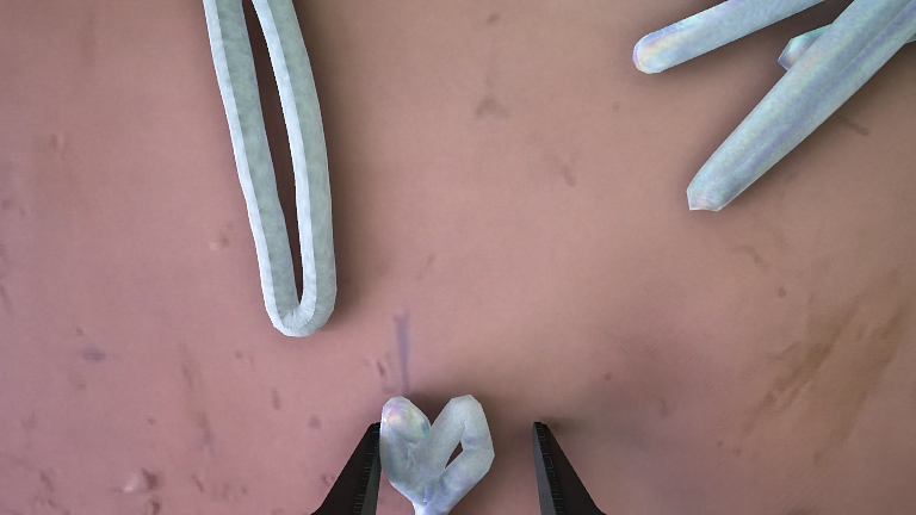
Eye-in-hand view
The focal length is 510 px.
From the fingertips, how would one move along the gripper's axes to arrive at the white fuzzy stem near (861, 44)? (in cm) Roughly is fine. Leave out the unit. Use signs: + is right and down and forward. Answer: 8, -9, 1
From the fingertips, how would one move along the gripper's axes to arrive at the white stem near (670, 41)? (in cm) Roughly is fine. Leave out the unit. Count right and down and forward as positive. Answer: 4, -9, 1
From the fingertips, how would one move along the gripper's axes to arrive at point (295, 93)? (in cm) Roughly is fine. Leave out the unit. Use signs: + is right and down and forward. Answer: -3, -8, 1
From the fingertips, how would one move along the gripper's axes to arrive at point (316, 219)? (in cm) Roughly is fine. Leave out the unit. Use signs: + is right and down and forward. Answer: -3, -5, 1
From the fingertips, how would one move along the gripper's axes to arrive at point (304, 100)? (in cm) Roughly is fine. Leave out the unit. Positive means right and down and forward. Answer: -3, -8, 1
